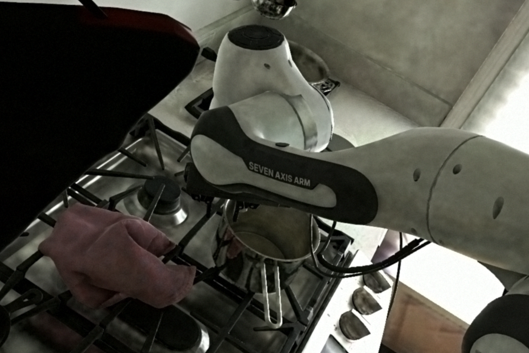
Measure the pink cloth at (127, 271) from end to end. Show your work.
Actual size ≈ 22.7 cm
Edges: (56, 221), (173, 304)
Apparent size = √((173 - 56)² + (304 - 221)²) = 143 px
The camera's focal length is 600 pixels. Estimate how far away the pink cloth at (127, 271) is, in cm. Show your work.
Distance = focal length × actual size / apparent size = 600 × 22.7 / 143 = 95.2 cm
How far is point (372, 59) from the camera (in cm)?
179.3
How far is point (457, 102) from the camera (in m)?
1.727
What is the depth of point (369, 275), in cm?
117.6
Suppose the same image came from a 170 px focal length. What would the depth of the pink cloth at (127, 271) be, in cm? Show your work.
Distance = focal length × actual size / apparent size = 170 × 22.7 / 143 = 27.0 cm
